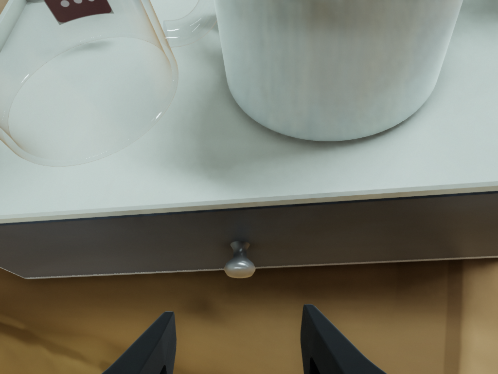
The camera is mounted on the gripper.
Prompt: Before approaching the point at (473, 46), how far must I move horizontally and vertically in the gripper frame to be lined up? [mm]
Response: It's 89 millimetres right and 78 millimetres up.

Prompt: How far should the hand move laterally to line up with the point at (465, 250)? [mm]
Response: 95 millimetres right, roughly.

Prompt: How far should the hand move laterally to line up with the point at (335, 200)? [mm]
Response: 31 millimetres right, roughly.

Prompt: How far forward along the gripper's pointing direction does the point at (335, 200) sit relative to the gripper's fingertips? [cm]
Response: 1.7 centimetres in the pointing direction.

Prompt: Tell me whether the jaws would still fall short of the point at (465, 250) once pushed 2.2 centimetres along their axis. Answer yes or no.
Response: yes

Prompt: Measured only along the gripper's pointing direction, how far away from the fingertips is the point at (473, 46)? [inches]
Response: Around 2.3 inches to go.

